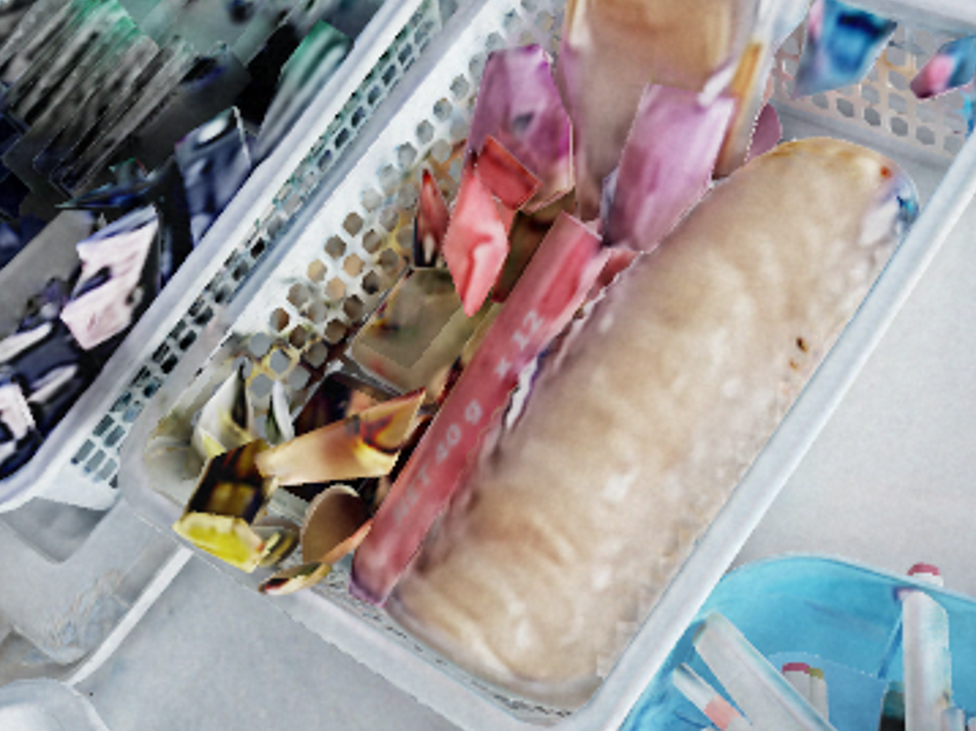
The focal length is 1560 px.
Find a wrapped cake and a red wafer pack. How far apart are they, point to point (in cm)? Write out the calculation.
Wrapped cake: pixel (710, 1), depth: about 65.1 cm
Red wafer pack: pixel (522, 317), depth: about 62.2 cm
Offset in the image plane: about 15.5 cm
Depth offset = 65.1 - 62.2 = 2.9 cm
Straight-line distance = sqrt(offset in the image plane^2 + depth offset^2) = sqrt(15.5^2 + 2.9^2) = 15.8 cm
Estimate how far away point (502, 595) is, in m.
0.561
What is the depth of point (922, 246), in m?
0.574
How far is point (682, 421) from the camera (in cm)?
57.3
